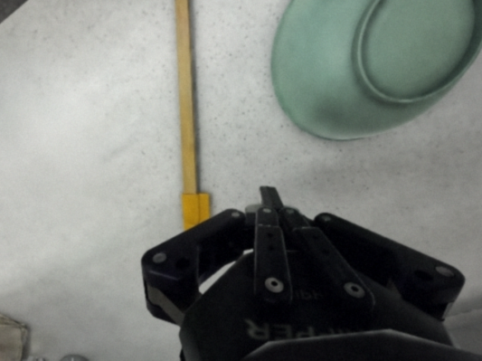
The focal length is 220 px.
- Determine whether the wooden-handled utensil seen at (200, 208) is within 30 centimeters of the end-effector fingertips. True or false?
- True
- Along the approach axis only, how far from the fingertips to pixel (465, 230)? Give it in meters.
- ~0.098 meters
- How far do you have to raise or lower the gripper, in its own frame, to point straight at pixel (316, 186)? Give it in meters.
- 0.033 meters down
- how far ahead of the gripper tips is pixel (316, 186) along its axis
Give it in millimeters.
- ~101 millimeters
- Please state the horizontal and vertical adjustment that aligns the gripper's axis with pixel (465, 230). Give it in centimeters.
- 27.4 centimeters right, 8.9 centimeters down
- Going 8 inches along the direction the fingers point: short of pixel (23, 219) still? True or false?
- False
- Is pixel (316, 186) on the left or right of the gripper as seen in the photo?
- Right
